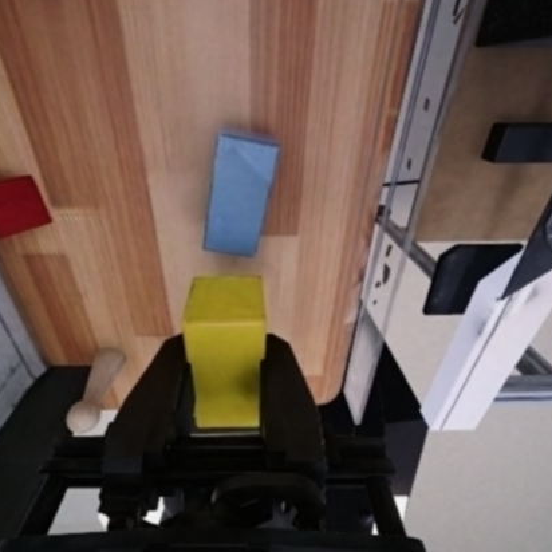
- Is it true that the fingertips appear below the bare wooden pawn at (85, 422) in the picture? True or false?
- false
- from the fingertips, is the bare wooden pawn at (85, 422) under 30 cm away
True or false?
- true
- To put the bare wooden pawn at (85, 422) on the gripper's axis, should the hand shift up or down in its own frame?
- down
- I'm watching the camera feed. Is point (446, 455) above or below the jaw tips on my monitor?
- below
